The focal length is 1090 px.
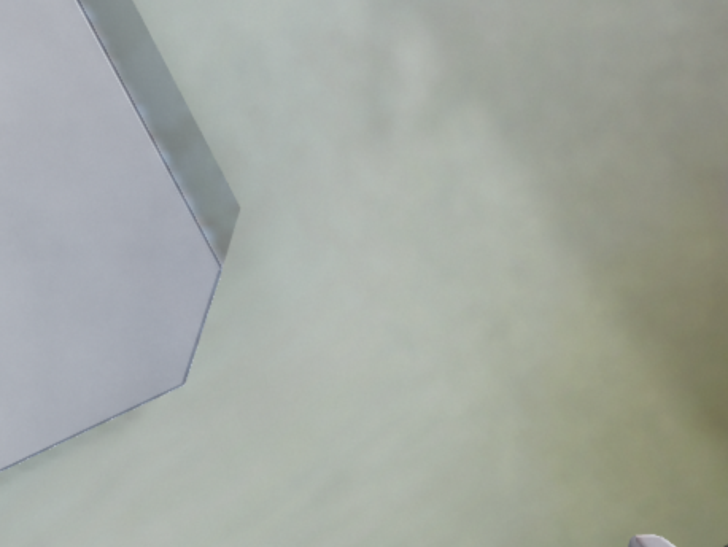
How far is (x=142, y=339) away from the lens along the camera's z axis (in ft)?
2.413

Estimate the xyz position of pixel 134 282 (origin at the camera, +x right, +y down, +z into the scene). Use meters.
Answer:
(-0.154, 0.006, 0.725)

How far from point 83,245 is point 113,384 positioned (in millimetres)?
99

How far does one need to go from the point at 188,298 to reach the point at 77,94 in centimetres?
15.0

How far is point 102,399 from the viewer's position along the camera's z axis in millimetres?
745

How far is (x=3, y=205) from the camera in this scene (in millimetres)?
708

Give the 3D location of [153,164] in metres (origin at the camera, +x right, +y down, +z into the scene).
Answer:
(-0.137, -0.071, 0.706)

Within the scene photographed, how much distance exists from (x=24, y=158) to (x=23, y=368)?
0.145 metres

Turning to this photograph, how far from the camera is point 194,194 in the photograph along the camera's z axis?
753mm

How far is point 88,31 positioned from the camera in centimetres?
68.3

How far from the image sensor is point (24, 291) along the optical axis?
28.47 inches

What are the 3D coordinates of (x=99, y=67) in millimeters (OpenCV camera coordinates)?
(-168, -130, 689)

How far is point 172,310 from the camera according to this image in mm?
732

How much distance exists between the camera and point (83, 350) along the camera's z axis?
0.736 meters

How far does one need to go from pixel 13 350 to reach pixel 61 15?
8.89 inches

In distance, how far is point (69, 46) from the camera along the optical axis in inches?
26.96
